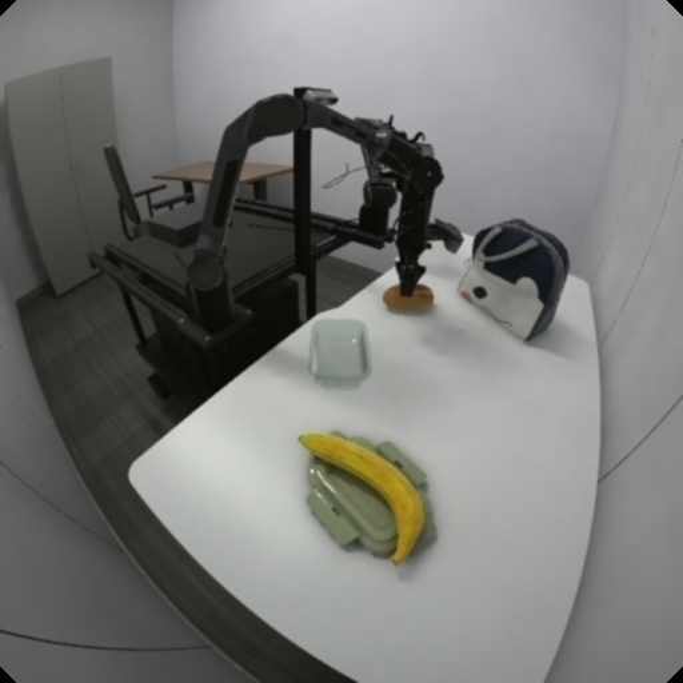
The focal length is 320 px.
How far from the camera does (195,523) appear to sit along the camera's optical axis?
33.2 centimetres

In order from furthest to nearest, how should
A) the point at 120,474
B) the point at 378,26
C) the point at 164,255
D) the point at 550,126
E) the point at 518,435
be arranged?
the point at 378,26 → the point at 550,126 → the point at 120,474 → the point at 164,255 → the point at 518,435

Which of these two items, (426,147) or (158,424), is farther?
(158,424)

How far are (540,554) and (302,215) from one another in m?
0.802

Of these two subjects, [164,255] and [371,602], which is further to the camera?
[164,255]

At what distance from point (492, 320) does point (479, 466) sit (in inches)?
15.21

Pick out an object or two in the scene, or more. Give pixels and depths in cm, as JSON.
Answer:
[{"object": "yellow banana", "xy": [328, 448], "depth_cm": 37.7}, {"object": "dark blue lunch bag", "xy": [527, 302], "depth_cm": 59.7}, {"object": "lunch box", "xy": [352, 359], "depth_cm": 56.6}]

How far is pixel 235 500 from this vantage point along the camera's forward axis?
363 millimetres

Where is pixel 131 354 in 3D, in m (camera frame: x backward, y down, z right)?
(-1.606, 0.073, -1.213)

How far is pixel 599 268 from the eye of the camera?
0.881 metres

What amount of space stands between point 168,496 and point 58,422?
4.923 ft

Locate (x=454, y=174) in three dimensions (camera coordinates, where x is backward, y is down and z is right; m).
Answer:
(-1.590, -0.944, 0.636)

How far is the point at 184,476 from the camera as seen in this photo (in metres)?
0.380

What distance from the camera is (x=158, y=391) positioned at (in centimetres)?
131.4

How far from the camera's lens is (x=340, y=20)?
1315mm

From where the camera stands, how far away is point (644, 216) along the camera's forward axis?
520mm

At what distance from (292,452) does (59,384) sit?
1.830 m

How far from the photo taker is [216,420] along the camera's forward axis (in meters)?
0.456
